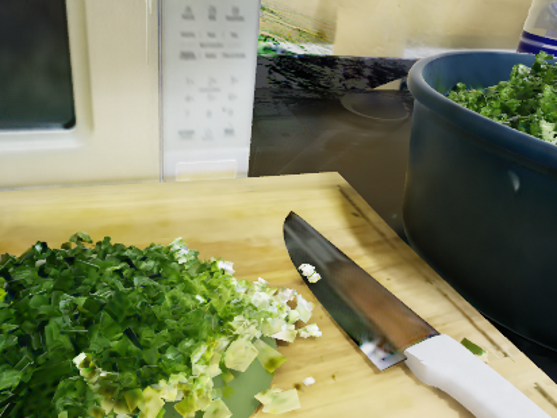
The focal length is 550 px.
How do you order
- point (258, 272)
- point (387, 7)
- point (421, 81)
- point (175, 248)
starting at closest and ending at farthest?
point (175, 248) < point (258, 272) < point (421, 81) < point (387, 7)

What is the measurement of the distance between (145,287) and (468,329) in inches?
7.80

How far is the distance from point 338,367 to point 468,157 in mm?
161

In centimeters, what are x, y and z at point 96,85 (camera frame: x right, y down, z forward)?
(-13.6, -9.3, 42.7)

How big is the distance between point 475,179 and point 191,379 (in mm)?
224

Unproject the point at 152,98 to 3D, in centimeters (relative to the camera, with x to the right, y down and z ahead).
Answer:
(-10.0, -8.8, 44.7)

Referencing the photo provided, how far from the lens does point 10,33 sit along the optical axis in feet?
1.307

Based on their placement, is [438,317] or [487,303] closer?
[438,317]

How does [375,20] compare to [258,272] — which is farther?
[375,20]

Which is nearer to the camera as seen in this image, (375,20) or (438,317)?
(438,317)

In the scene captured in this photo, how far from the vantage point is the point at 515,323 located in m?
0.366

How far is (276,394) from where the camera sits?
27.7cm

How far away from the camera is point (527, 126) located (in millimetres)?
354

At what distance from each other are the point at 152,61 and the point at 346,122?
376mm

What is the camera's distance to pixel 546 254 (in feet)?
1.082

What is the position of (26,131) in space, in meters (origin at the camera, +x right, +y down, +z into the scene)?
(-0.191, -0.058, 0.433)

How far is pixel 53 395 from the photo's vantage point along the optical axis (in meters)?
0.235

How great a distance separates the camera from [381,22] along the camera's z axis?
2.886ft

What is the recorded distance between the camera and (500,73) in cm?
57.2

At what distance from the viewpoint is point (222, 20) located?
0.437 metres

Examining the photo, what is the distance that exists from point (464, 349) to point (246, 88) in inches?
11.07

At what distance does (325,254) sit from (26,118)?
247mm

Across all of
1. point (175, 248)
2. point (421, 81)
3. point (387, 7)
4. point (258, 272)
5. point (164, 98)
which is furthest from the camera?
point (387, 7)
